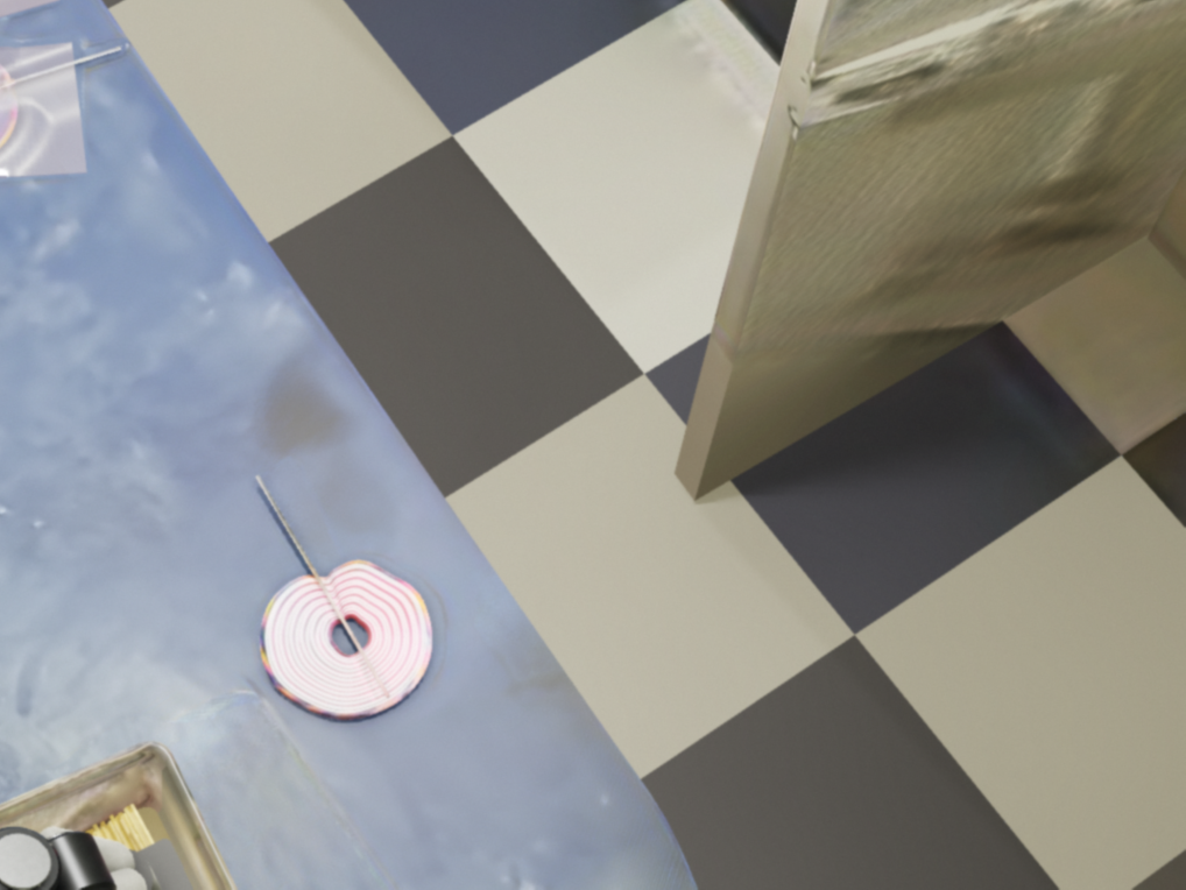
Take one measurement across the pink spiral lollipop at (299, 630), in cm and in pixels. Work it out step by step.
Actual size ≈ 12.7 cm
Opposite edges: (268, 674), (350, 561)
Size in pixels = √((350 − 268)² + (674 − 561)²) = 140 px
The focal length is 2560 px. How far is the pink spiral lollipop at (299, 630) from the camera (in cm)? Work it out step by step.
Depth = focal length × actual size / size in pixels = 2560 × 12.7 / 140 = 232.2 cm
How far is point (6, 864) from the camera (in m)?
1.849
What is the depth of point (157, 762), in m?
2.110
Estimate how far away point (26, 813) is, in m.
2.091
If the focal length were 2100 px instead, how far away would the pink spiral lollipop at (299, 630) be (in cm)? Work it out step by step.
Depth = focal length × actual size / size in pixels = 2100 × 12.7 / 140 = 190.5 cm
